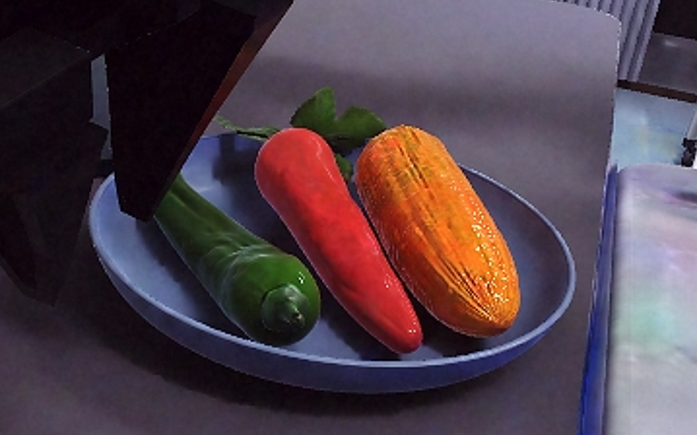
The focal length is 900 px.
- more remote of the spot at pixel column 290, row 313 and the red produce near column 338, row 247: The red produce near column 338, row 247.
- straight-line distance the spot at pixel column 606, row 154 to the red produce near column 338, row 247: 11.1 inches.
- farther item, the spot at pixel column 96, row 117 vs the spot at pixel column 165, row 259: The spot at pixel column 96, row 117.
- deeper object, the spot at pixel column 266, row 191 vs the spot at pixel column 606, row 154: The spot at pixel column 606, row 154.
